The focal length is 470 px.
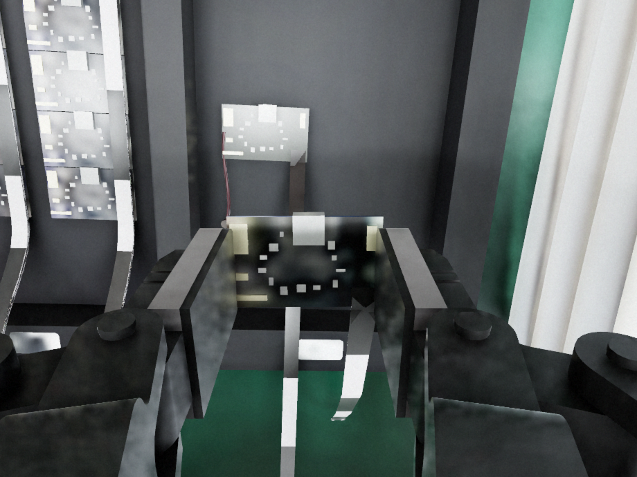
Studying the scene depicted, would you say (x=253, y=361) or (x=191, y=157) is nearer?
(x=191, y=157)

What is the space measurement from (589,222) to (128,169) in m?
0.182

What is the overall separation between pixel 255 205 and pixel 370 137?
0.058m

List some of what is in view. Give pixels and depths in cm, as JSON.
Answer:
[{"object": "black cabled circuit board", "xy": [311, 245], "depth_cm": 10.7}]

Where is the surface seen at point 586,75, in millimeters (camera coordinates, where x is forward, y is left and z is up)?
(183, -104, 64)

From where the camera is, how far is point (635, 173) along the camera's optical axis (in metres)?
0.147

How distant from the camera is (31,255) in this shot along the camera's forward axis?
210 millimetres

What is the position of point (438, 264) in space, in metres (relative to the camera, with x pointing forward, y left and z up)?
(0.096, -0.024, -0.005)

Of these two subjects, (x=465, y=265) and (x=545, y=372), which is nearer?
(x=545, y=372)

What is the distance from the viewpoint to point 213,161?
201 mm

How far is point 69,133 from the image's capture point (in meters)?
0.192

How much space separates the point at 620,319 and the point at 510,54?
99 mm

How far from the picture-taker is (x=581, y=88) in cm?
18.6

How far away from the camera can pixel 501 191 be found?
22.1cm

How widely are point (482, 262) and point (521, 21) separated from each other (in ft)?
0.306

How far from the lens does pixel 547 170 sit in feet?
0.683

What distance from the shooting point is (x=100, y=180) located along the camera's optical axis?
0.650 feet

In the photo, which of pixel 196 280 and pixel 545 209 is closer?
pixel 196 280
